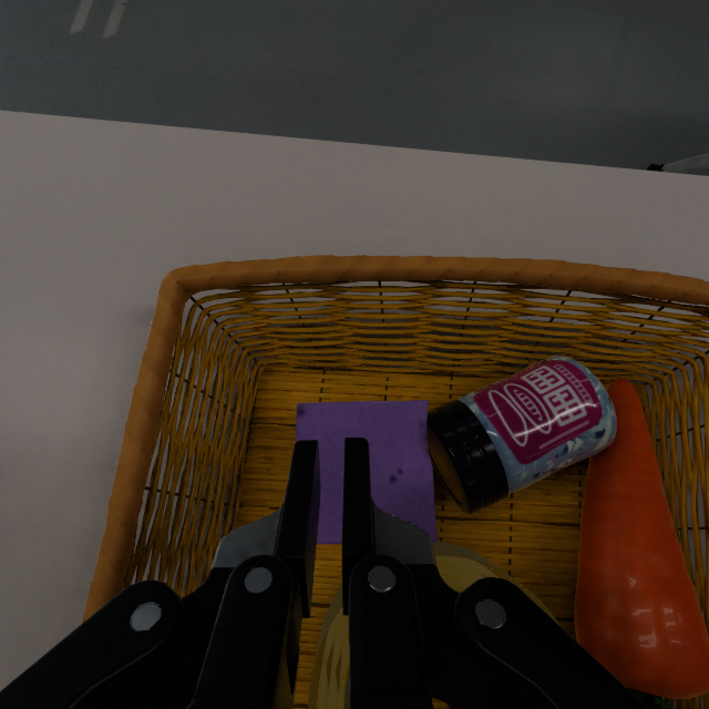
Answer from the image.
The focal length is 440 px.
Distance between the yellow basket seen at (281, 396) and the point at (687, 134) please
1465 mm
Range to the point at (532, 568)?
231 mm
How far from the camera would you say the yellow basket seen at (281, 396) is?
254 mm
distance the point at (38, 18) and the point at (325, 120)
917 mm
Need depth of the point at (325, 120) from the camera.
1205 mm
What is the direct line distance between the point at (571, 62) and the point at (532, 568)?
1483 mm
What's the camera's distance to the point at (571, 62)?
1254 mm
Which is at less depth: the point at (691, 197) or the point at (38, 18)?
The point at (691, 197)
